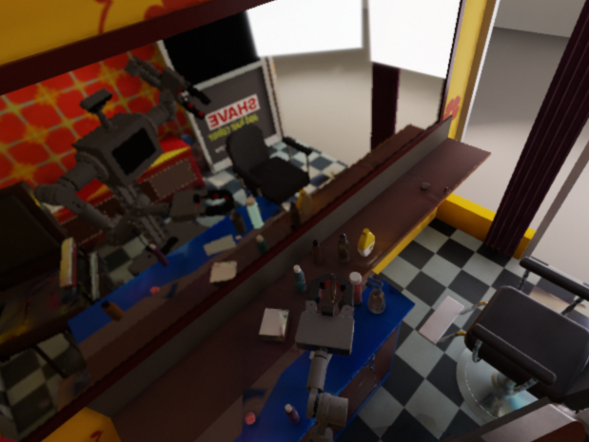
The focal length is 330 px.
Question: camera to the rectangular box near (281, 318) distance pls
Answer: 4.4 ft.

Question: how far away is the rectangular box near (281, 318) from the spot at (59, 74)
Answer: 3.4 ft.

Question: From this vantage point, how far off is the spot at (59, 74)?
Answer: 2.2 ft.

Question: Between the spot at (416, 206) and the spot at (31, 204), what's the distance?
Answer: 5.2 ft.

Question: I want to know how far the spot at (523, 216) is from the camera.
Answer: 6.8 ft.

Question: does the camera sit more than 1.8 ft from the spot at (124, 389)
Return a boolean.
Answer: True

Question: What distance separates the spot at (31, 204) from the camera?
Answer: 2.5 ft.

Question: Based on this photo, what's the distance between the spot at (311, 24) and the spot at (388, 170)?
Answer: 3.2 ft.

